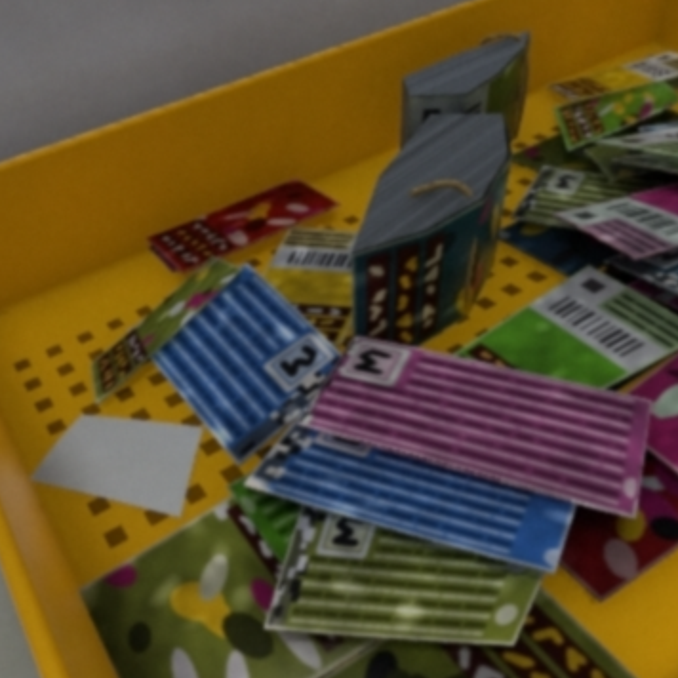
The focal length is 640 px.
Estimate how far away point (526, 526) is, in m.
0.09
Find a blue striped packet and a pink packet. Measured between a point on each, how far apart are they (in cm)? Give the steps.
Blue striped packet: pixel (246, 395), depth ≈ 11.8 cm
Pink packet: pixel (402, 416), depth ≈ 10.2 cm
Gap across the image ≈ 2.5 cm
Depth gap = 11.8 − 10.2 = 1.6 cm
Straight-line distance = √(gap across the image² + depth gap²) = √(2.5² + 1.6²) = 3.0 cm
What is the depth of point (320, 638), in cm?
8.6
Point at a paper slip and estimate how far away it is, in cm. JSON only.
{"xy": [141, 478], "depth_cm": 10.9}
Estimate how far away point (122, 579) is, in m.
0.10
